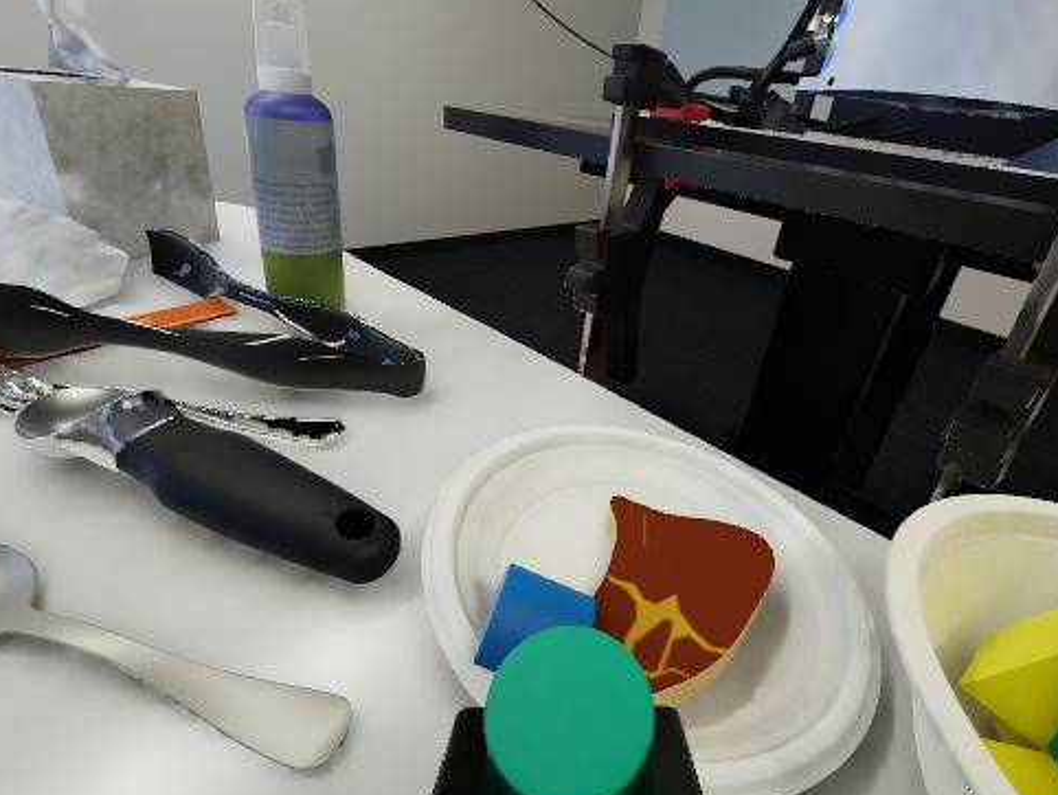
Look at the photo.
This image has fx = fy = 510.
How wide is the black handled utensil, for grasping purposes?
about 3.7 centimetres

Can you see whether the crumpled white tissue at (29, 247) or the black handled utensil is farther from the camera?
the crumpled white tissue

